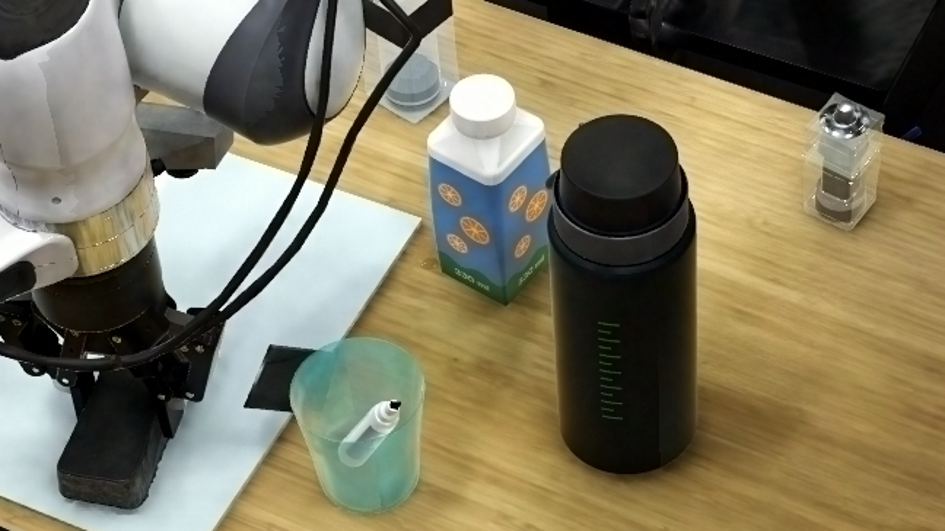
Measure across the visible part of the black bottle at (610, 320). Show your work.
Actual size ≈ 8.1 cm
Edges: (552, 324), (696, 316)
Apparent size = √((696 − 552)² + (324 − 316)²) = 144 px
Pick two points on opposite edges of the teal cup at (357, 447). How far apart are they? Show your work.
Actual size ≈ 10.4 cm
Edges: (357, 337), (357, 513)
Apparent size = 513 − 337 = 176 px
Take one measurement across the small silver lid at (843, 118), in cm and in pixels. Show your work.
Actual size ≈ 3.1 cm
Edges: (819, 118), (870, 118)
Apparent size = 870 − 819 = 51 px
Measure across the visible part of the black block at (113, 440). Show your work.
Actual size ≈ 5.6 cm
Edges: (75, 423), (160, 462)
Apparent size = √((160 − 75)² + (462 − 423)²) = 94 px
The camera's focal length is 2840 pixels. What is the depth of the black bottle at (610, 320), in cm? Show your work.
Distance = focal length × actual size ÷ apparent size = 2840 × 8.1 ÷ 144 = 159.8 cm
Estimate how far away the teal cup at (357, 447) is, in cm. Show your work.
Distance = focal length × actual size ÷ apparent size = 2840 × 10.4 ÷ 176 = 167.8 cm
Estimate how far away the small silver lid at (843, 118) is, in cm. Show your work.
Distance = focal length × actual size ÷ apparent size = 2840 × 3.1 ÷ 51 = 172.6 cm
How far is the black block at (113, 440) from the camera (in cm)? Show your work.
Distance = focal length × actual size ÷ apparent size = 2840 × 5.6 ÷ 94 = 169.2 cm
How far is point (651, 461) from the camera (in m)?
1.664
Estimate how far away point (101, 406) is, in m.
1.700
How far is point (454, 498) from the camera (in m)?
1.675
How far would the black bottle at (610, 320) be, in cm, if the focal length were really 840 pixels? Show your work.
Distance = focal length × actual size ÷ apparent size = 840 × 8.1 ÷ 144 = 47.2 cm
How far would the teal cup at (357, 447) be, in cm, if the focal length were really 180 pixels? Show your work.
Distance = focal length × actual size ÷ apparent size = 180 × 10.4 ÷ 176 = 10.6 cm
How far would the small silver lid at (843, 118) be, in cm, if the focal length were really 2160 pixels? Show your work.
Distance = focal length × actual size ÷ apparent size = 2160 × 3.1 ÷ 51 = 131.3 cm
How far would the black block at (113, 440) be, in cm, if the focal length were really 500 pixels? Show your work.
Distance = focal length × actual size ÷ apparent size = 500 × 5.6 ÷ 94 = 29.8 cm
